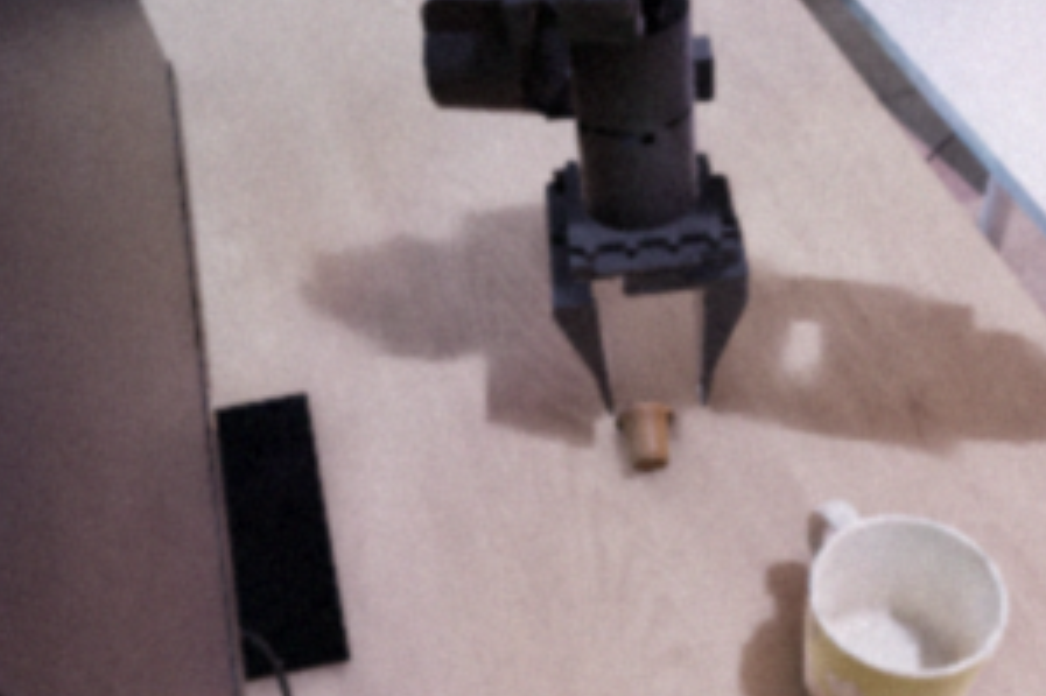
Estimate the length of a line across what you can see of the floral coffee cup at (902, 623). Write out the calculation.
Real size ≈ 8.2 cm
Edge pixels: (805, 620), (1003, 627)
Size in the image = √((1003 - 805)² + (627 - 620)²) = 198 px
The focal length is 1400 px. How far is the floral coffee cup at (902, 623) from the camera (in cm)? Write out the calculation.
Distance from the camera = focal length · real size / size in the image = 1400 · 8.2 / 198 = 58.0 cm
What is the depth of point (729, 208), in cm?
72.9
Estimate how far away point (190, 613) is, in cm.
53.3
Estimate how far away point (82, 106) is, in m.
0.580
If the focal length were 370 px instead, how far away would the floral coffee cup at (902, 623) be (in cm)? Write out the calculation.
Distance from the camera = focal length · real size / size in the image = 370 · 8.2 / 198 = 15.3 cm
